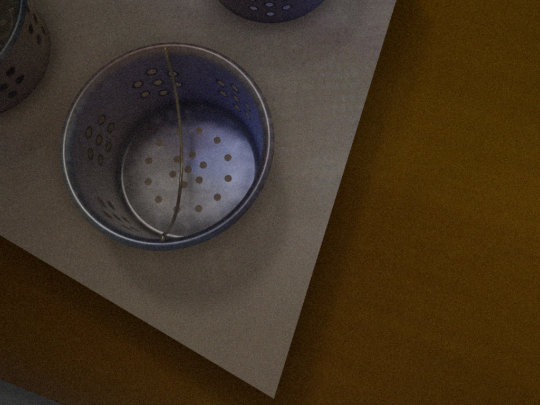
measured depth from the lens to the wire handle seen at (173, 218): 17.8 cm.
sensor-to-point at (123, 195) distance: 20.5 cm.
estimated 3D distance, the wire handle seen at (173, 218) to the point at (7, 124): 9.5 cm.
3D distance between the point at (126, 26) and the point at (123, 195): 7.7 cm.
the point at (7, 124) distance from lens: 21.6 cm.
